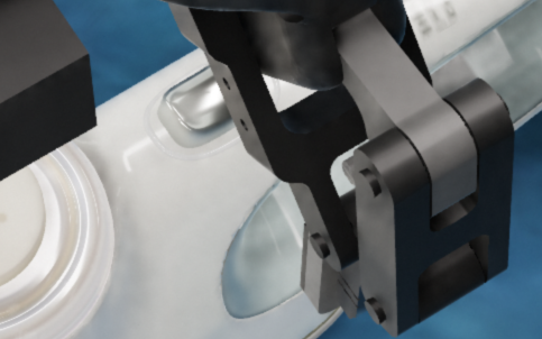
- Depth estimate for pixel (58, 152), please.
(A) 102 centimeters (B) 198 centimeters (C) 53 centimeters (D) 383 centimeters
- C
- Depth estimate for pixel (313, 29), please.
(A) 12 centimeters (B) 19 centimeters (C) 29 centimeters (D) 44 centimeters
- D
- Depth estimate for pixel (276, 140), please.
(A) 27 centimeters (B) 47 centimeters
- B
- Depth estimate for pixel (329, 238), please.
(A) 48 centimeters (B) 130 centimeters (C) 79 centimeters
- A
